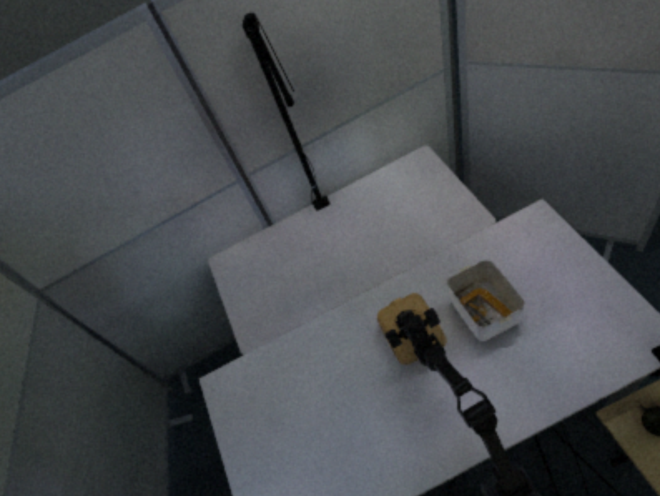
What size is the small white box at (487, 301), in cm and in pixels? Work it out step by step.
Real span ≈ 27.0 cm
Opposite edges: (463, 268), (507, 329)
Span in pixels = √((507 − 463)² + (329 − 268)²) = 75 px
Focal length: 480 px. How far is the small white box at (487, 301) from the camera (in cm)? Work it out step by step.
Distance = focal length × real span / span in pixels = 480 × 27.0 / 75 = 172.8 cm
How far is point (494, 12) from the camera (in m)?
1.86
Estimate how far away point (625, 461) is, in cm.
213.4
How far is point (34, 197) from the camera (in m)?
1.76
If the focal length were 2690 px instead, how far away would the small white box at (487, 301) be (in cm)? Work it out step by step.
Distance = focal length × real span / span in pixels = 2690 × 27.0 / 75 = 968.4 cm
